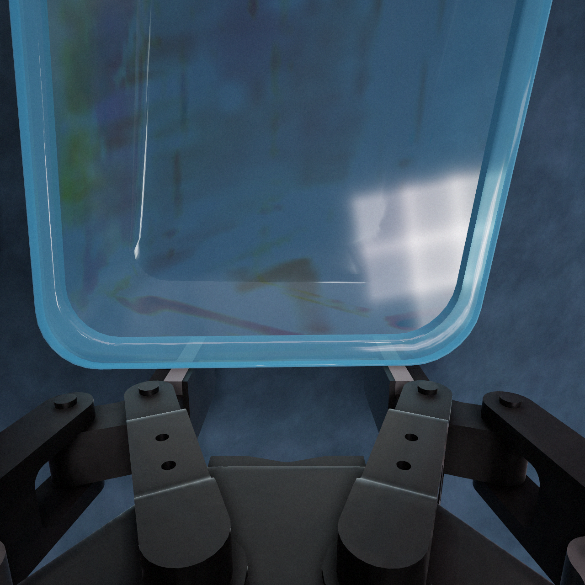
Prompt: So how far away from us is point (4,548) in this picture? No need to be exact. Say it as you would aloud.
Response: seven centimetres

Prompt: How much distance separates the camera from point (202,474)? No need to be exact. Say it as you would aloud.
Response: seven centimetres

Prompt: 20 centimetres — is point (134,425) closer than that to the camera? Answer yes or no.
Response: yes

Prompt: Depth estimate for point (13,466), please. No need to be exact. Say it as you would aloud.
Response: eight centimetres

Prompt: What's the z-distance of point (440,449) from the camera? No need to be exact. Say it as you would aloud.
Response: eight centimetres

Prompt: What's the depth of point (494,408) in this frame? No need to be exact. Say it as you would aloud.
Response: ten centimetres

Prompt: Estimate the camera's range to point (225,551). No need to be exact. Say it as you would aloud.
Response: six centimetres

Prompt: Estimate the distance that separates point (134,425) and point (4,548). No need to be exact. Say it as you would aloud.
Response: three centimetres

